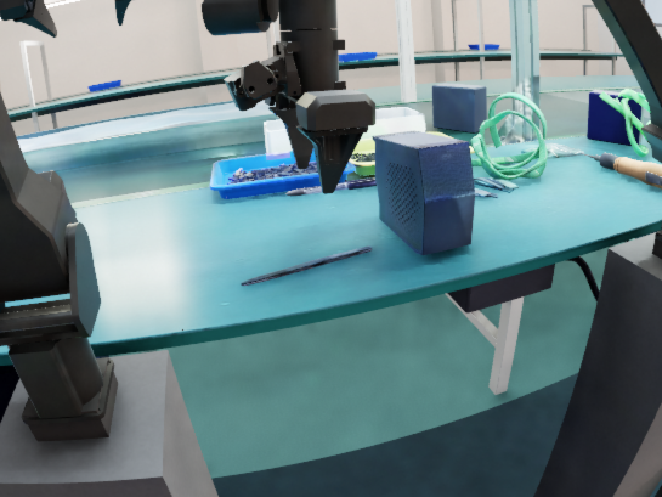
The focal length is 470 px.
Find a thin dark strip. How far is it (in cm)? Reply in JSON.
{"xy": [259, 280], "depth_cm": 47.3}
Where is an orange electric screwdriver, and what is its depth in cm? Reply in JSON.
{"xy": [658, 174], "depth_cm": 58.0}
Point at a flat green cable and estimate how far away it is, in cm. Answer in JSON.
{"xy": [539, 169], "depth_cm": 68.6}
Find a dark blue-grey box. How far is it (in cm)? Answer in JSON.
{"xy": [465, 100], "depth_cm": 101.7}
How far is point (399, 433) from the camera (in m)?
1.09
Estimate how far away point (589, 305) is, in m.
1.47
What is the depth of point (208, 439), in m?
1.13
